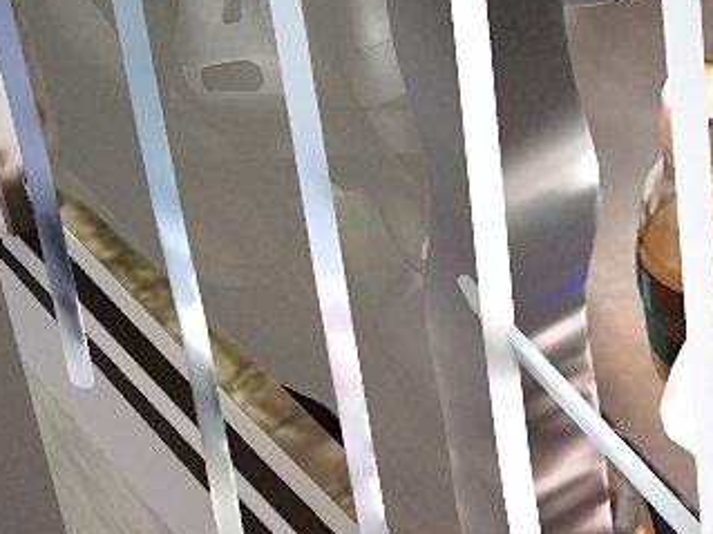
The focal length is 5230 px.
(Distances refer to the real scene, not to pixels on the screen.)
| point-to-point distance the spot at 593,77–the spot at 633,191 | 8 centimetres |
| the spot at 597,273 distance from viewpoint | 281 centimetres |
| the spot at 644,291 z distance from camera | 269 centimetres |
| the spot at 593,77 z-depth | 289 centimetres |
| the spot at 669,418 observed depth | 245 centimetres |
| point-to-point distance the spot at 597,273–the spot at 644,291 | 12 centimetres |
| straight-line distance the spot at 669,418 to the spot at 651,43 | 48 centimetres |
